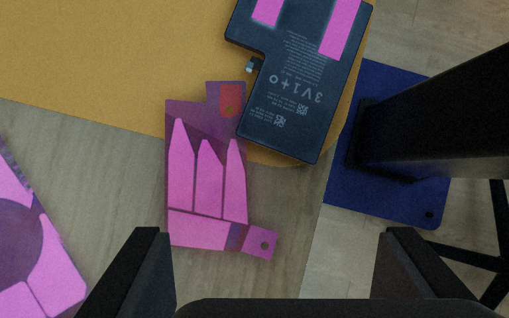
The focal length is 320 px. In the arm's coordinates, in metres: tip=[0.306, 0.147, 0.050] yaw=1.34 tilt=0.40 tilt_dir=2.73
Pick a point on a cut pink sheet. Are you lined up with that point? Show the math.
Cut pink sheet: pixel (191, 170)
Going straight down, the gripper lands at: (255, 228)
Error right in the image ≈ -0.031 m
Error up in the image ≈ 0.029 m
Image right, in the arm's axes = (cos(yaw), sin(yaw)) = (cos(1.34), sin(1.34)) = (0.229, 0.973)
Image up, in the arm's axes = (-sin(yaw), cos(yaw)) = (-0.973, 0.229)
Move = error right × image right + error up × image up = -0.031 × (0.229, 0.973) + 0.029 × (-0.973, 0.229) = (-0.035, -0.024) m
Target = tip + move = (0.306, 0.147) + (-0.035, -0.024) = (0.271, 0.123) m
Length of the move = √((-0.035)² + (-0.024)²) = 0.042 m
Lined up (within 0.02 m)? 0.042 ≥ 0.02, so no
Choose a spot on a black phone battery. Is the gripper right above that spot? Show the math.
Black phone battery: pixel (320, 60)
Going straight down, the gripper lands at: (255, 228)
Error right in the image ≈ 0.033 m
Error up in the image ≈ 0.084 m
Image right, in the arm's axes = (cos(yaw), sin(yaw)) = (cos(1.34), sin(1.34)) = (0.229, 0.973)
Image up, in the arm's axes = (-sin(yaw), cos(yaw)) = (-0.973, 0.229)
Move = error right × image right + error up × image up = 0.033 × (0.229, 0.973) + 0.084 × (-0.973, 0.229) = (-0.074, 0.051) m
Target = tip + move = (0.306, 0.147) + (-0.074, 0.051) = (0.232, 0.198) m
Length of the move = √((-0.074)² + 0.051²) = 0.090 m
Lined up (within 0.02 m)? 0.090 ≥ 0.02, so no
